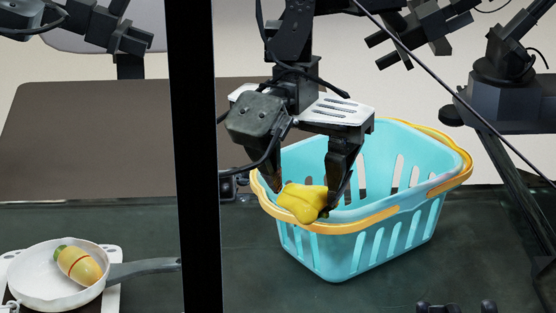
> Please tell me the depth of the point at (535, 93) as seen from the camera.
1448 mm
> Please tell me the depth of the point at (24, 307) as seen from the camera.
1041 mm
> Please tell me the depth of the toy food at pixel (63, 255) as seen from the camera.
1072 mm
> Please tell me the depth of the point at (332, 291) as seen from the camera.
1122 mm
> Please tell me the depth of the point at (427, 187) as seen from the camera.
1101 mm
> Please tell me the depth of the point at (276, 208) as seen from the camera.
1076 mm
